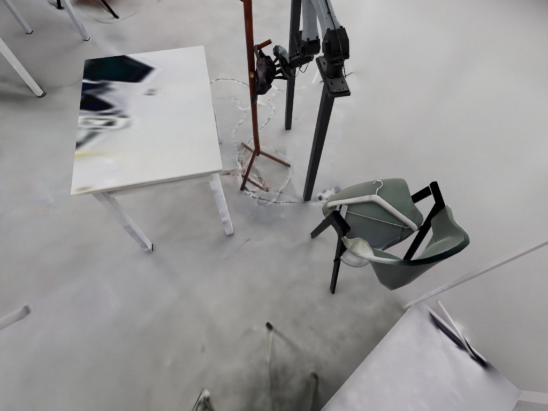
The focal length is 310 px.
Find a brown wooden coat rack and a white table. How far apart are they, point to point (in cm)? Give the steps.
Brown wooden coat rack: pixel (258, 150), depth ~ 198.8 cm
White table: pixel (155, 103), depth ~ 145.6 cm
Offset in the image plane ~ 47.2 cm
Depth offset = 198.8 - 145.6 = 53.2 cm
Straight-line distance = sqrt(offset in the image plane**2 + depth offset**2) = sqrt(47.2**2 + 53.2**2) = 71.1 cm
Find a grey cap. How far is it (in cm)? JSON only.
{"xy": [269, 69], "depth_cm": 141.8}
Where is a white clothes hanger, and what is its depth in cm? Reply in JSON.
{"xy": [386, 205], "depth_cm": 151.7}
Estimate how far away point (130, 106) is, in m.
1.45
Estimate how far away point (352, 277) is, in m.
1.84
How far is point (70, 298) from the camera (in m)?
1.77
